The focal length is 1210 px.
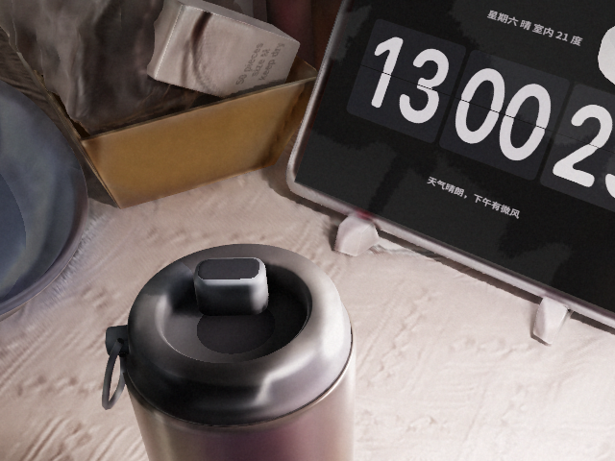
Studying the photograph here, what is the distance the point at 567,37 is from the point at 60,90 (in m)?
0.31

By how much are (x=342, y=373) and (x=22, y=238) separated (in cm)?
37.2

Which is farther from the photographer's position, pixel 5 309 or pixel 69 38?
pixel 69 38

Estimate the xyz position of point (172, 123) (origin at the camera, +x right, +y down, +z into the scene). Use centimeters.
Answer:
(-8.4, -6.7, 75.5)

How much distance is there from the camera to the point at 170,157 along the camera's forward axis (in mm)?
774

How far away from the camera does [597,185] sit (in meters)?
0.68

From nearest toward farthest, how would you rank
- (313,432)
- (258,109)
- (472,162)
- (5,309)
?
(313,432)
(5,309)
(472,162)
(258,109)

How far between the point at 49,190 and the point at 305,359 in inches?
15.68

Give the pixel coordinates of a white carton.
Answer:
(213, 48)

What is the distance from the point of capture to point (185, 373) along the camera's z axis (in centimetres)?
42.9

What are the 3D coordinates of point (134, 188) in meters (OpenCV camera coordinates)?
(-0.112, -0.027, 0.781)

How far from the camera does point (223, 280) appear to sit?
1.500 feet

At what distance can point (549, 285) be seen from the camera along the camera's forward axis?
0.69 m

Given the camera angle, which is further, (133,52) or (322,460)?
(133,52)

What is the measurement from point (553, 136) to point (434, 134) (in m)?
0.07

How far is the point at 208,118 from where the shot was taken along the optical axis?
0.77m

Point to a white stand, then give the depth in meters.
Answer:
[356,240], 0.740 meters

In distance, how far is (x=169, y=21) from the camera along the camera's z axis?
71.9 centimetres

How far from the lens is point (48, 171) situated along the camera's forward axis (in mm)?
796
